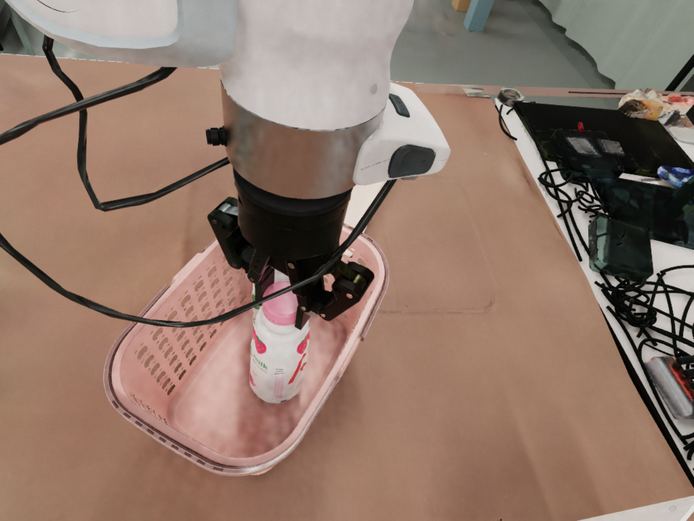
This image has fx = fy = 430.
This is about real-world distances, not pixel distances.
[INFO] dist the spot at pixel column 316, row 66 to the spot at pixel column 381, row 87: 4.2 cm
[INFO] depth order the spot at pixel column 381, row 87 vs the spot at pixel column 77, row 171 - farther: the spot at pixel column 77, row 171
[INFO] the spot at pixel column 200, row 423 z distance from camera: 51.7 cm
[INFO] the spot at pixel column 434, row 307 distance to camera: 67.7 cm
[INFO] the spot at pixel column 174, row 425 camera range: 51.0 cm
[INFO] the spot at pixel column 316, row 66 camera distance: 17.9 cm
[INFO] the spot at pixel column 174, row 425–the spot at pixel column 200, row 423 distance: 2.9 cm
